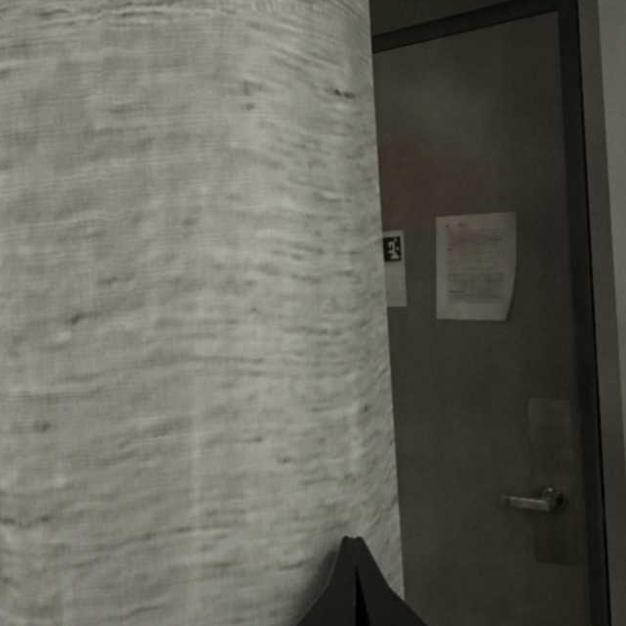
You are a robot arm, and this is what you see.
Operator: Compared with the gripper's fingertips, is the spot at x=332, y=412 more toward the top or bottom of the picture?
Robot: Top.
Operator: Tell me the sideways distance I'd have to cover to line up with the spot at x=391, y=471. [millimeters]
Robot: Right: 15 mm.
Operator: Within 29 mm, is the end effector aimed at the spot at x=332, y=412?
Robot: No.
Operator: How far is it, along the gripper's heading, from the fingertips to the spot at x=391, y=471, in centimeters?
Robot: 4 cm.
